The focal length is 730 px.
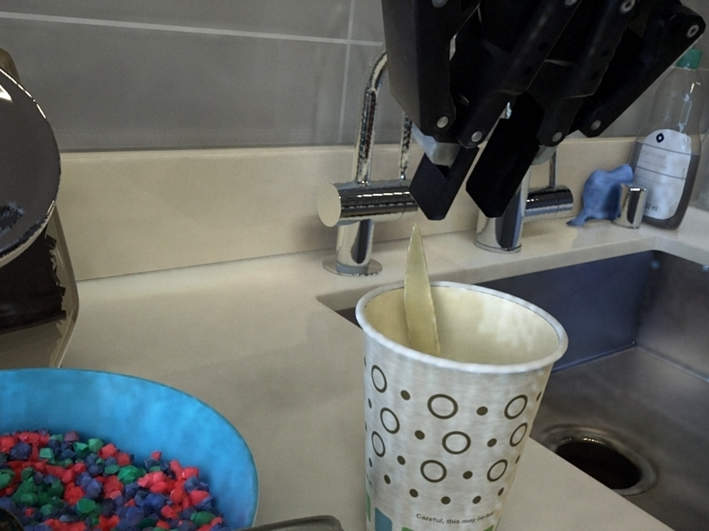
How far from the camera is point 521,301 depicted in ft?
1.102

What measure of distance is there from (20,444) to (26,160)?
138 mm

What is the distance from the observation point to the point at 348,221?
0.659m

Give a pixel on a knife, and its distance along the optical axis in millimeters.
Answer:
(424,322), 340 millimeters

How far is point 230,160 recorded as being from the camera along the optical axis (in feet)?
2.107

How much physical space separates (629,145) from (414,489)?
2.703 feet

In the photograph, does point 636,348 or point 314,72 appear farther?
point 636,348

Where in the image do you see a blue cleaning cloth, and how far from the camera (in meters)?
(595, 197), 0.959 meters

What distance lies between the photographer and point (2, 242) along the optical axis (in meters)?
0.343

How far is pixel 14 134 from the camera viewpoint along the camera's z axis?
1.193ft

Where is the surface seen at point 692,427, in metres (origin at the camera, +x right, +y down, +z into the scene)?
(0.374, 0.180, 0.805)

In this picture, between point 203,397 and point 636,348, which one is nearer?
point 203,397

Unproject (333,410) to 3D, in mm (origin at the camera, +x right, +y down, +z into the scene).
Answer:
(-13, 89, 449)

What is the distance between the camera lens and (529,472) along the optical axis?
0.407 m

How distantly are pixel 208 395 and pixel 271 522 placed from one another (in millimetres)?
121

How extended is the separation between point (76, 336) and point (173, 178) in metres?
0.168

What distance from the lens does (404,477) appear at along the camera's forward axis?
0.302 metres

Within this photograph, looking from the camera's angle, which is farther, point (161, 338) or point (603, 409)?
point (603, 409)

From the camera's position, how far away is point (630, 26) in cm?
28.1
